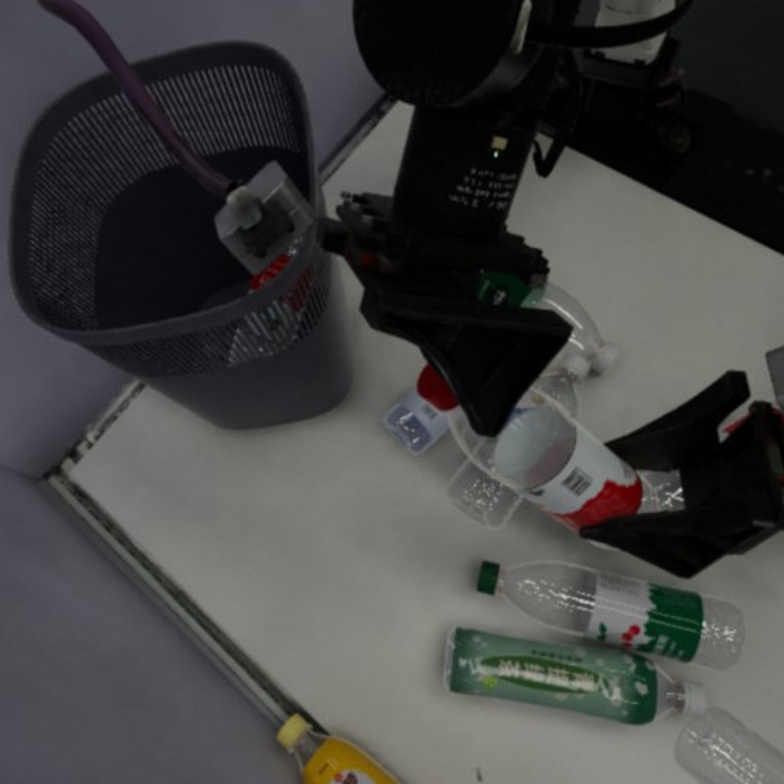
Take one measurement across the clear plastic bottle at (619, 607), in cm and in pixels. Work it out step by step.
Real span ~ 6.2 cm
Endpoints: (610, 643), (627, 577)
Span in the image = sqrt((627 - 610)**2 + (643 - 577)**2) = 68 px
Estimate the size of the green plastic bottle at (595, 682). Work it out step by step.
Real span ~ 21.1 cm
Endpoints: (445, 657), (689, 698)
Span in the image = sqrt((689 - 445)**2 + (698 - 657)**2) = 247 px
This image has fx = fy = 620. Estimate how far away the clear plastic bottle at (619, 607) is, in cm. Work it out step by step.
Distance from the camera = focal length * real span / span in the image = 620 * 6.2 / 68 = 56.5 cm
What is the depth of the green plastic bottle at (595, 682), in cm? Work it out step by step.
Distance from the camera = focal length * real span / span in the image = 620 * 21.1 / 247 = 53.0 cm
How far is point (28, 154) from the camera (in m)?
0.512
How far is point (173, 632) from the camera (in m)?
0.673
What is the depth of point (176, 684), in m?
0.558
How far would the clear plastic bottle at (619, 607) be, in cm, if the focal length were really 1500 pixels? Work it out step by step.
Distance from the camera = focal length * real span / span in the image = 1500 * 6.2 / 68 = 136.8 cm
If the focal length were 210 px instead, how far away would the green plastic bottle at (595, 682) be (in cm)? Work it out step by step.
Distance from the camera = focal length * real span / span in the image = 210 * 21.1 / 247 = 17.9 cm
